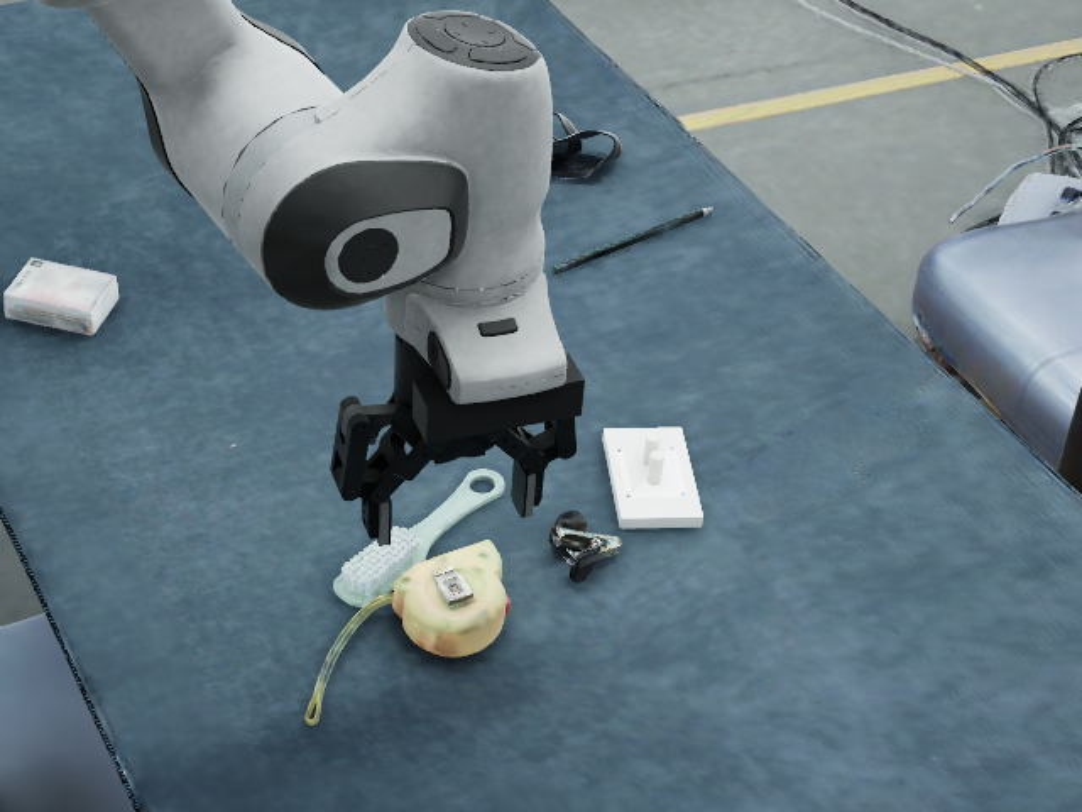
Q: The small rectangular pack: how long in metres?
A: My estimate is 0.08 m.
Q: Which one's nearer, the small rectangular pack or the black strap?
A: The small rectangular pack, I think.
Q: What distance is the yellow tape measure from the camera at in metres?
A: I'd estimate 1.25 m.
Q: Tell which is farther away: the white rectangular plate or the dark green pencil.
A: The dark green pencil is farther.
